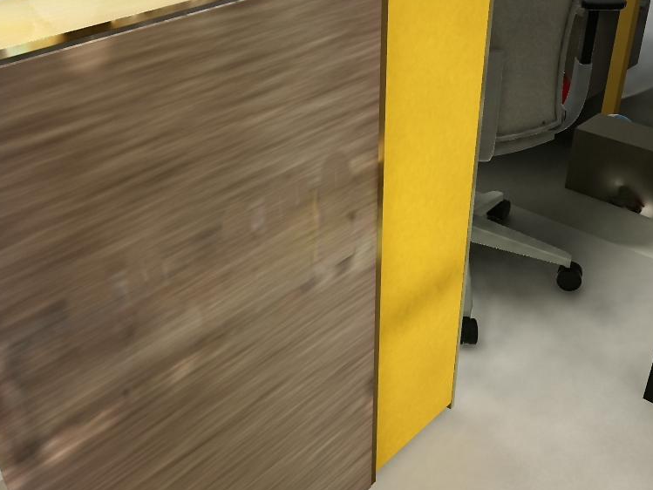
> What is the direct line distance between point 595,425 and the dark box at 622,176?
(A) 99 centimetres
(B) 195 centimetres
(A) 99 centimetres
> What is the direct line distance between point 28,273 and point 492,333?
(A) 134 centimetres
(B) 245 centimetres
(A) 134 centimetres
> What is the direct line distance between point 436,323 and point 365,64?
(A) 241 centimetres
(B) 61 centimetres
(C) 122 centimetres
(B) 61 centimetres
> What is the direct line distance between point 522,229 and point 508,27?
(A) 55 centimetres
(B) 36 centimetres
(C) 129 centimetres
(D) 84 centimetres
(D) 84 centimetres
